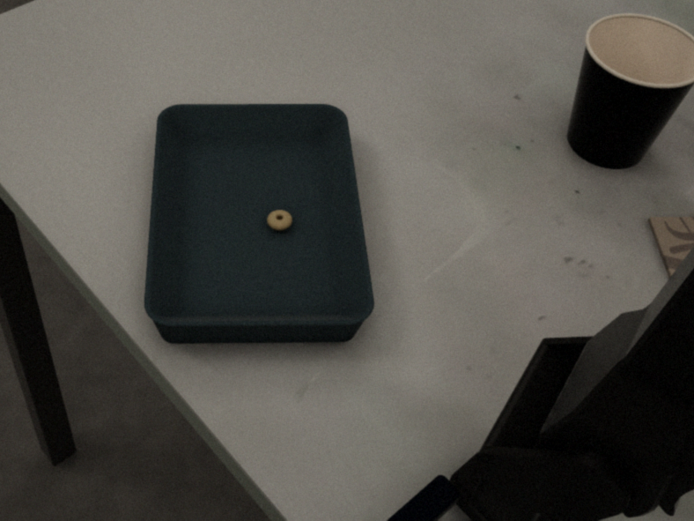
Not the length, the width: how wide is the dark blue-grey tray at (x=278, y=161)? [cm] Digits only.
15.0
